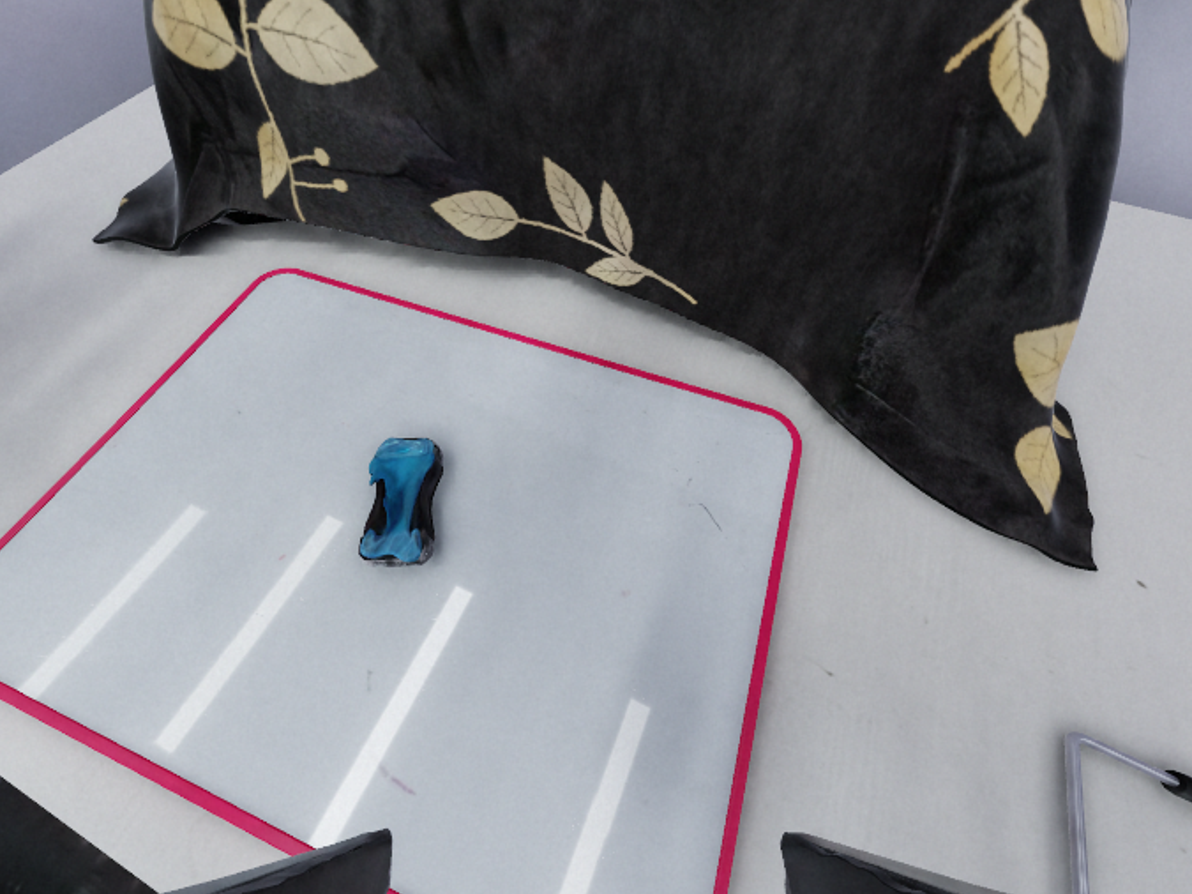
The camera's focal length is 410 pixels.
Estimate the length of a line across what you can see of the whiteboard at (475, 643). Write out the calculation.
Actual size ≈ 42.1 cm
Opposite edges: (26, 512), (755, 726)
Size in pixels = √((755 − 26)² + (726 − 512)²) = 760 px
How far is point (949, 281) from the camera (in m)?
0.208
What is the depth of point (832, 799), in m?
0.188
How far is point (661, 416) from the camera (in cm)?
26.6
